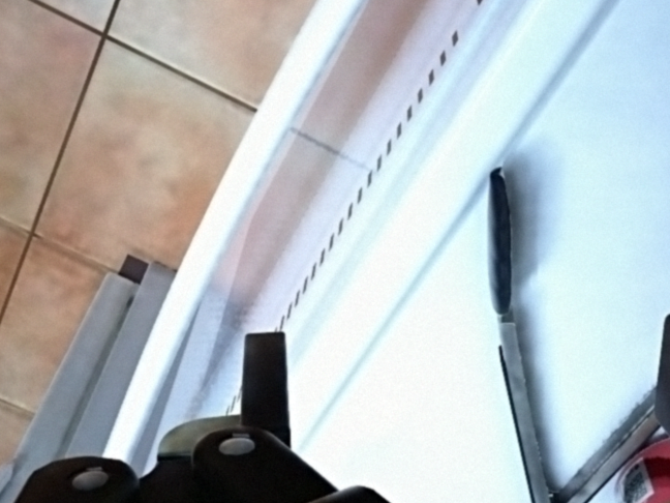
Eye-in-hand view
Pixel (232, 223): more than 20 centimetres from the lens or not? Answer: yes
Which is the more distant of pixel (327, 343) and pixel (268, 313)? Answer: That would be pixel (268, 313).
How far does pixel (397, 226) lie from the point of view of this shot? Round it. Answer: 35 centimetres, roughly.
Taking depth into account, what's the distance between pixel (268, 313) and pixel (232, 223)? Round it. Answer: It comes to 11 centimetres.
